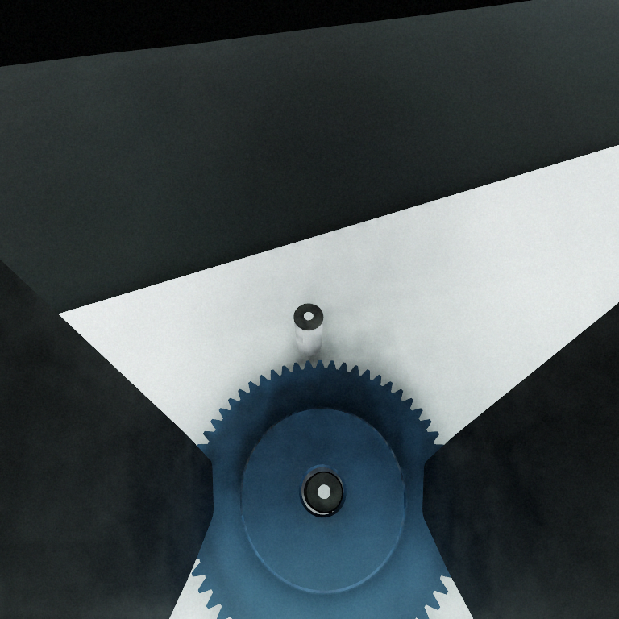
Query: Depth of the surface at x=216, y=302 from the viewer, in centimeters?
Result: 11.6 centimetres
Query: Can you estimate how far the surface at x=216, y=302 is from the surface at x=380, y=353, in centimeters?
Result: 5.4 centimetres
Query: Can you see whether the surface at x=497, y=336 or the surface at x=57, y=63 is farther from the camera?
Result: the surface at x=57, y=63
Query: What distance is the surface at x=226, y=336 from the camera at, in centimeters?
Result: 11.1 centimetres
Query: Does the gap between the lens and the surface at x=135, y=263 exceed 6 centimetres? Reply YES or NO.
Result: YES
